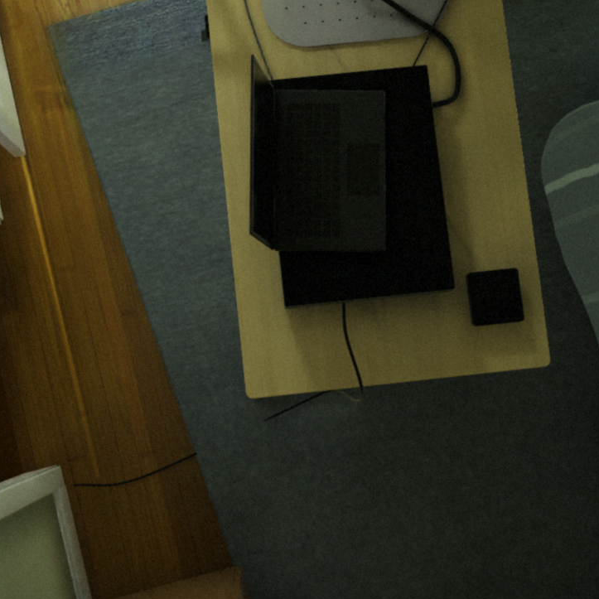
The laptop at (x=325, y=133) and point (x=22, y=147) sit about 1.35 m from each other.
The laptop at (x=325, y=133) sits 2.07 m from the camera.
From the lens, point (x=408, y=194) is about 2.08 m away.
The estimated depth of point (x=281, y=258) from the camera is 2.07 m.
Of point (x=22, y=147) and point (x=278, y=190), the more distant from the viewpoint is point (x=22, y=147).
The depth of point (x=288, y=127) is 2.07 m.
